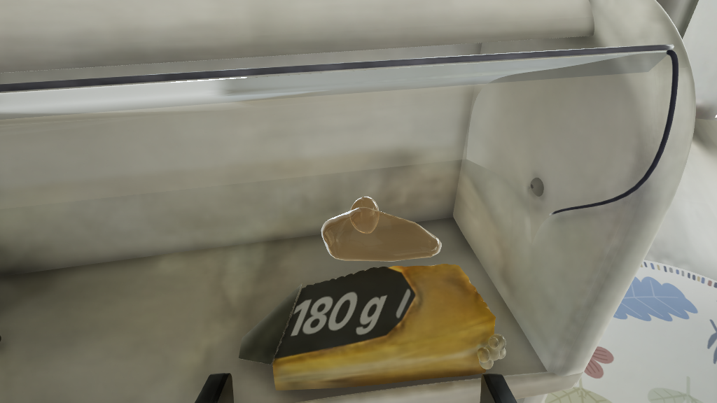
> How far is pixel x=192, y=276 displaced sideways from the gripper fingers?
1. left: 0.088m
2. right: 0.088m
1. left: 0.088m
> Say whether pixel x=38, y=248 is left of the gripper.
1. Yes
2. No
1. Yes
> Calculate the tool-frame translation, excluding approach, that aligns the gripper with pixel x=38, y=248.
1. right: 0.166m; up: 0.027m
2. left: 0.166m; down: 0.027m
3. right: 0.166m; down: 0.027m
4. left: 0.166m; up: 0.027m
4. left: 0.166m; up: 0.027m
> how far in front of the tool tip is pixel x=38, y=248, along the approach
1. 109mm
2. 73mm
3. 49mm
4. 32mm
2. 73mm
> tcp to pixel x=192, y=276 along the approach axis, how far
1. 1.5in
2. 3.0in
2. 3.0in
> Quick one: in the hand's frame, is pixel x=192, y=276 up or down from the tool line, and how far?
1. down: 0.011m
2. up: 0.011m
2. up: 0.011m
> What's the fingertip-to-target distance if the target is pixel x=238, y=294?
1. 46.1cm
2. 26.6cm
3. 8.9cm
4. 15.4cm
3. 8.9cm
